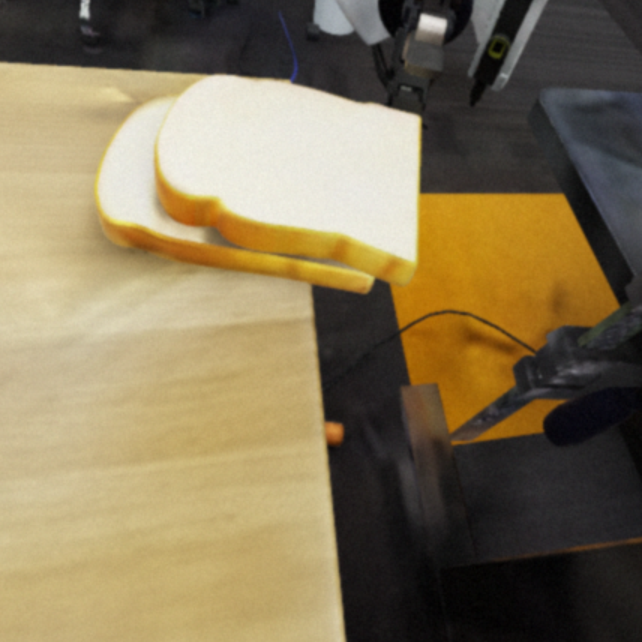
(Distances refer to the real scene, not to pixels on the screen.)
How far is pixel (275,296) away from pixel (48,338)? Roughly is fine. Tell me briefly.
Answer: Straight-line distance, pixel (275,296) to pixel (48,338): 4 in.
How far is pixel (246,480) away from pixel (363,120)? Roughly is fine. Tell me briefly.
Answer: Straight-line distance, pixel (246,480) to pixel (363,120): 7 in.
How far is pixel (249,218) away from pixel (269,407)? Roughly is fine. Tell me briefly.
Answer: Straight-line distance, pixel (249,218) to pixel (269,407): 3 in.
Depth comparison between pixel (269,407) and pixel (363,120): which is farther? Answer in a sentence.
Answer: In terms of distance to the camera, between pixel (269,407) and pixel (363,120) the larger belongs to pixel (363,120).
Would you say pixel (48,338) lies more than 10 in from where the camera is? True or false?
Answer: False.
